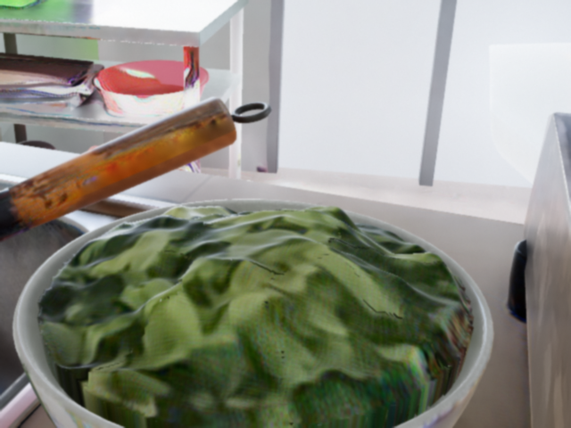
Which one is farther, camera-wise: the chopped greens at column 294, row 235 or the wok at column 70, row 176? Answer in a sentence. Answer: Given the chopped greens at column 294, row 235 and the wok at column 70, row 176, the farther one from the lens is the wok.
Which one is farther, camera-wise: the spot at pixel column 420, row 401 or the spot at pixel column 449, row 300? Answer in a sentence. Answer: Given the spot at pixel column 420, row 401 and the spot at pixel column 449, row 300, the farther one from the lens is the spot at pixel column 449, row 300.
Which one is farther, camera-wise: the spot at pixel column 173, row 262 or the spot at pixel column 466, row 268? Answer in a sentence. Answer: Given the spot at pixel column 173, row 262 and the spot at pixel column 466, row 268, the farther one from the lens is the spot at pixel column 466, row 268.
Which one is farther, camera-wise: the spot at pixel column 171, row 31 or the spot at pixel column 456, row 363? Answer in a sentence. Answer: Given the spot at pixel column 171, row 31 and the spot at pixel column 456, row 363, the farther one from the lens is the spot at pixel column 171, row 31.
What's the distance to the spot at pixel column 136, row 376 from the camera position? Give it in centimetres. Answer in a sentence. Answer: Relative to the camera, the spot at pixel column 136, row 376 sits at a depth of 20.7 centimetres.
